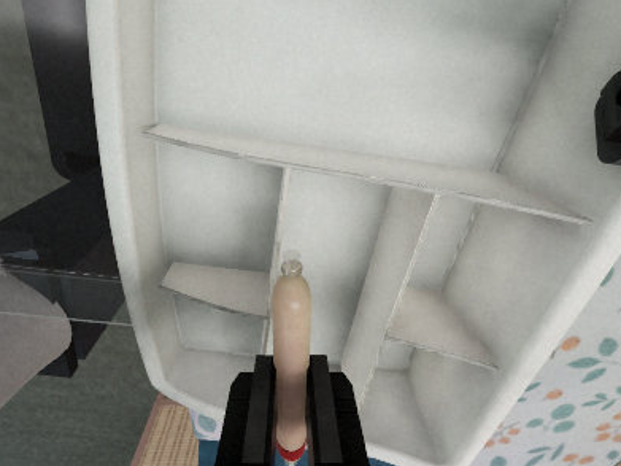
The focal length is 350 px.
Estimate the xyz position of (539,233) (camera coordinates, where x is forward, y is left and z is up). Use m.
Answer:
(0.124, -0.076, -0.002)

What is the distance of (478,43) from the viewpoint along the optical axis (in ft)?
0.439

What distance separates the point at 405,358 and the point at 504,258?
86mm

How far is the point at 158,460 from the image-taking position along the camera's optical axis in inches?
46.23

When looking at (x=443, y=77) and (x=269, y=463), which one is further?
(x=443, y=77)

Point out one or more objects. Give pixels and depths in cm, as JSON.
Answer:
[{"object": "sausage", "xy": [288, 322], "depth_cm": 8.7}]

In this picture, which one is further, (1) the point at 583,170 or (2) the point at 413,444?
(2) the point at 413,444

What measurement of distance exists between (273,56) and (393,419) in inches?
6.63

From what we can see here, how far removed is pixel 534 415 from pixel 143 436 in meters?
1.363

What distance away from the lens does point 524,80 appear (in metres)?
0.140

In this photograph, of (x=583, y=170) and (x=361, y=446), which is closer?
(x=361, y=446)

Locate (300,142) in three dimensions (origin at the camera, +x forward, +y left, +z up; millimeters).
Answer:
(143, 5, 34)

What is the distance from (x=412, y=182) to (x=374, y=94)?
4.3 cm

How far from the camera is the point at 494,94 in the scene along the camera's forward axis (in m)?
0.141

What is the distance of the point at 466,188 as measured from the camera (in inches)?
4.60

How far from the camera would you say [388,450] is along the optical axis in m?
0.152

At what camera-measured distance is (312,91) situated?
136mm

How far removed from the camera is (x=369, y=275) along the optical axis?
0.540ft
